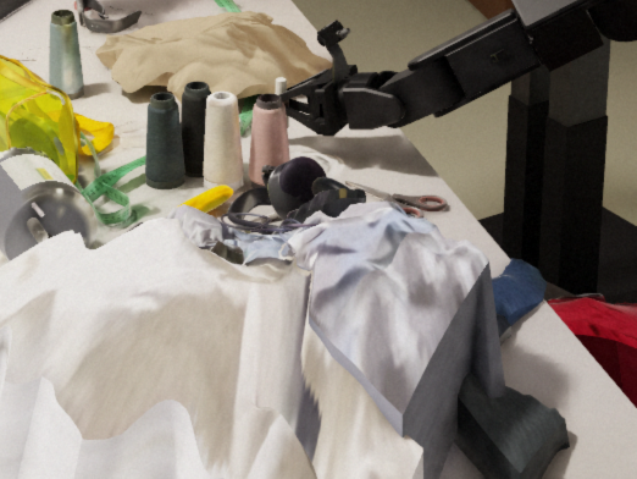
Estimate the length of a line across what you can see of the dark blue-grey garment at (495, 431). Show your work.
Actual span ≈ 10.6 cm
Endpoints: (457, 417), (555, 454)
Span in the image = √((555 − 457)² + (454 − 417)²) = 105 px
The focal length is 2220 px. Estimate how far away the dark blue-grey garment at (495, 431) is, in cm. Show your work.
Distance from the camera = focal length × actual span / span in the image = 2220 × 10.6 / 105 = 224.1 cm
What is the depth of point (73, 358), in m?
2.138
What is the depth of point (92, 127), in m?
2.982
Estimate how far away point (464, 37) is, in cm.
277.8
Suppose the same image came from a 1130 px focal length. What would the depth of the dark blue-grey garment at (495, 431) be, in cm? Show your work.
Distance from the camera = focal length × actual span / span in the image = 1130 × 10.6 / 105 = 114.1 cm
